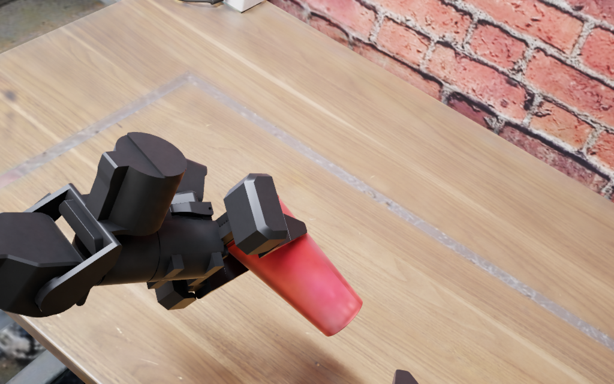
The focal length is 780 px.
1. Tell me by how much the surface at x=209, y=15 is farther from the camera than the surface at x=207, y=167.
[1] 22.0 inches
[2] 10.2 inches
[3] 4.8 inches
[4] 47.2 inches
[2] 10.2 inches
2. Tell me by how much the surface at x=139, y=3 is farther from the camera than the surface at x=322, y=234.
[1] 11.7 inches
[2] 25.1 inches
[1] 11.7 inches
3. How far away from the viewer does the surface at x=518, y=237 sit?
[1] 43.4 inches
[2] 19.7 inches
[1] 43.4 inches
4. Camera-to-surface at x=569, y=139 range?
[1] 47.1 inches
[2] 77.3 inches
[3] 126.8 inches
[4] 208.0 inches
[1] 47.1 inches
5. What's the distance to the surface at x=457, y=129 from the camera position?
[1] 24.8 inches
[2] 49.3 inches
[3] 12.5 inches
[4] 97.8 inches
[2] 49.3 inches
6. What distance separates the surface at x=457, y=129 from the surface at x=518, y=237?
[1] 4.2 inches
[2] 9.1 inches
[2] 9.1 inches
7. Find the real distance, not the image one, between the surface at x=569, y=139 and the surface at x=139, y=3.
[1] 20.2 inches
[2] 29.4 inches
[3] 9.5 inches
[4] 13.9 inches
[2] 29.4 inches
